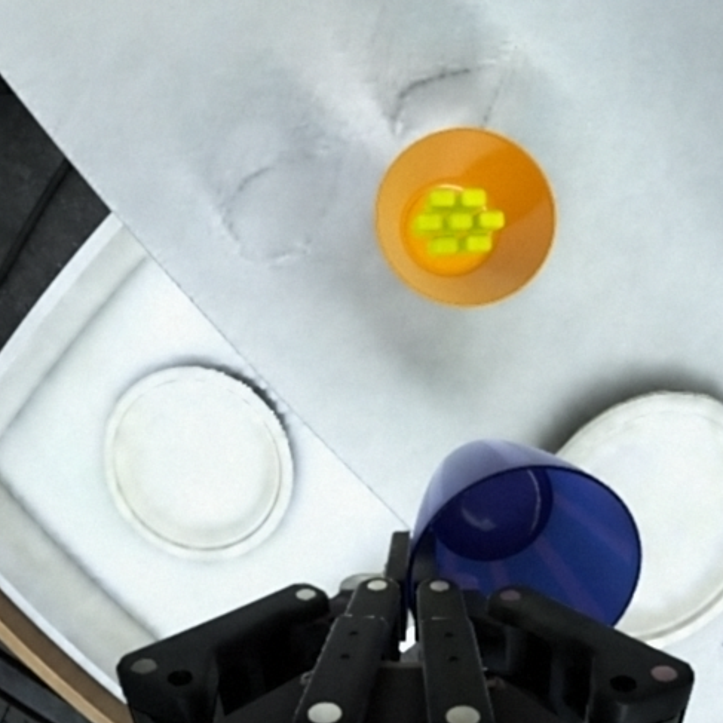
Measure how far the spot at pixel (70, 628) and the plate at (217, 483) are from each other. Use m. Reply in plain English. Straight-line distance, the spot at pixel (70, 628) to the plate at (217, 483): 0.197 meters.
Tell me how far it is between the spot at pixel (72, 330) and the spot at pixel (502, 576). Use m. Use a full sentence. The real-world distance between the spot at pixel (72, 330) and the spot at pixel (502, 576) is approximately 0.420 meters.
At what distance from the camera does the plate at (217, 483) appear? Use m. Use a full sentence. Measured from the camera, the plate at (217, 483) is 0.522 meters away.
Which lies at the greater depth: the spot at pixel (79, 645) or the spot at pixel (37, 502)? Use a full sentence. Of the spot at pixel (79, 645) and the spot at pixel (37, 502), the one sitting further away is the spot at pixel (37, 502).
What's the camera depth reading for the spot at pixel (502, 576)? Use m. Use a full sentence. Measured from the camera, the spot at pixel (502, 576) is 0.233 meters away.
